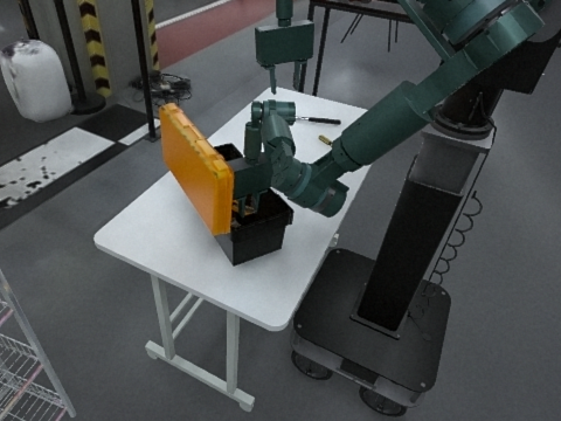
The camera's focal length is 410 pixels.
The toolbox @ x=192, y=153 and pixel x=258, y=308 sit about 0.40 m from each other.
Depth comparison of the toolbox @ x=192, y=153 and pixel x=545, y=254: the farther is pixel x=545, y=254.
Between pixel x=258, y=308 and pixel x=13, y=197, the greater distance from the camera belongs to pixel x=13, y=197.
The camera sees pixel x=142, y=406 at a depth of 1.48 m.
In this photo, of pixel x=283, y=221 and pixel x=140, y=420, the more distant one is pixel x=140, y=420.
Pixel x=66, y=323 is at a depth of 1.70 m.
Taking depth into account, pixel x=142, y=406 and pixel x=13, y=197 are 1.55 m apart.
Taking depth into account, pixel x=283, y=221 and pixel x=545, y=254 are 1.95 m apart.
